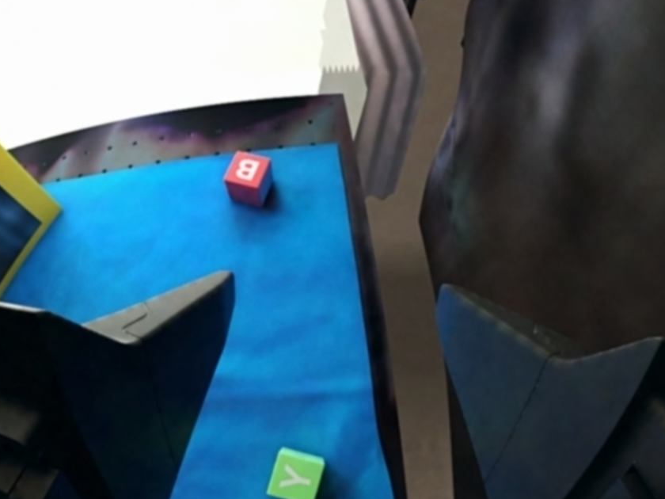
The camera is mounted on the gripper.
With respect to the TCP, which is closer, the green cube at (x=294, y=481) or the red cube at (x=253, y=188)? the green cube
Relative to the TCP, is the surface at (x=115, y=282) off to the right? Return a boolean. false
What's the remaining forward stroke to the surface at (x=115, y=282)? 158 mm
